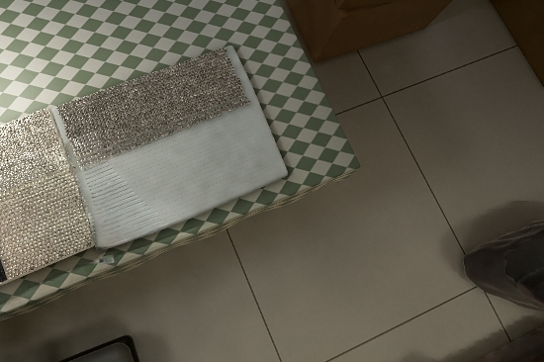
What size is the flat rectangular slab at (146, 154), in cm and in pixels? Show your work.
Physical size ≈ 41.0 cm
Endpoints: (75, 180), (263, 113)
Size in pixels = √((263 - 75)² + (180 - 113)²) = 200 px
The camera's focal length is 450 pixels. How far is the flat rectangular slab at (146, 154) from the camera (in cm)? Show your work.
Distance = focal length · physical size / size in pixels = 450 · 41.0 / 200 = 92.2 cm
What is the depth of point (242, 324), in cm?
154.4
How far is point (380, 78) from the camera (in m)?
1.858
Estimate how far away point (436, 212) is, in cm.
172.5
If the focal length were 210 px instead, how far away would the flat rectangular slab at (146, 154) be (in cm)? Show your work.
Distance = focal length · physical size / size in pixels = 210 · 41.0 / 200 = 43.0 cm
